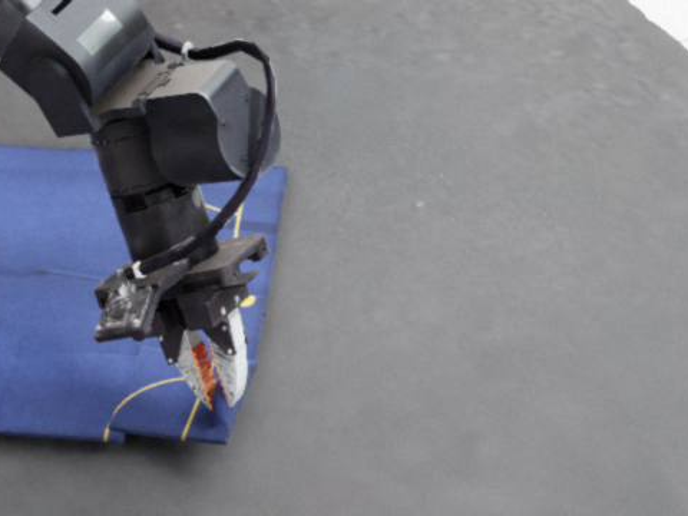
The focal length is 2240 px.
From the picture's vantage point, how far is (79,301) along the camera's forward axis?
5.140 ft

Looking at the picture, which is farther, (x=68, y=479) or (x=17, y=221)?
(x=17, y=221)

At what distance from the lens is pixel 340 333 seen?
1.573 meters

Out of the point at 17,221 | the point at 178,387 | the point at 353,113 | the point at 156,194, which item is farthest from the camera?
the point at 353,113

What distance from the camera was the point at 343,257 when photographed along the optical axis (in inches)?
63.90

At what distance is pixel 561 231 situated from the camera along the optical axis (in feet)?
5.427

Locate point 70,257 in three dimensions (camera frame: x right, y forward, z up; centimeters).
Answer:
(-19.5, 160.0, 0.1)

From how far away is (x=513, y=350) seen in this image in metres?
1.571

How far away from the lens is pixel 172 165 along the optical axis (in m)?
1.379

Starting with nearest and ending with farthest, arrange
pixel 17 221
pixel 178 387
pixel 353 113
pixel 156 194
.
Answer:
pixel 156 194 < pixel 178 387 < pixel 17 221 < pixel 353 113

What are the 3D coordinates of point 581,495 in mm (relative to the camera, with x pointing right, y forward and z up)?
(157, 1488, -157)

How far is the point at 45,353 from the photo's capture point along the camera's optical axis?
5.035ft

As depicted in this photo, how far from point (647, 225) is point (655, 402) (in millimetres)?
170

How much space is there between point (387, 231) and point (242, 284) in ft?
0.794

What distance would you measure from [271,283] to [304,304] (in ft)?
0.101

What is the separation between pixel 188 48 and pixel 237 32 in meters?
0.369

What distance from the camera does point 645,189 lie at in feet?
5.542

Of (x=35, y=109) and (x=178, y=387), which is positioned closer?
(x=178, y=387)

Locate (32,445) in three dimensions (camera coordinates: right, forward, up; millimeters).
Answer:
(-207, 1489, -124)

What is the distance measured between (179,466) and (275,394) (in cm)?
9.0

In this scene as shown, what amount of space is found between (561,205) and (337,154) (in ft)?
0.566

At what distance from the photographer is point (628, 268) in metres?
1.632

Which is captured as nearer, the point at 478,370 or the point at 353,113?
the point at 478,370
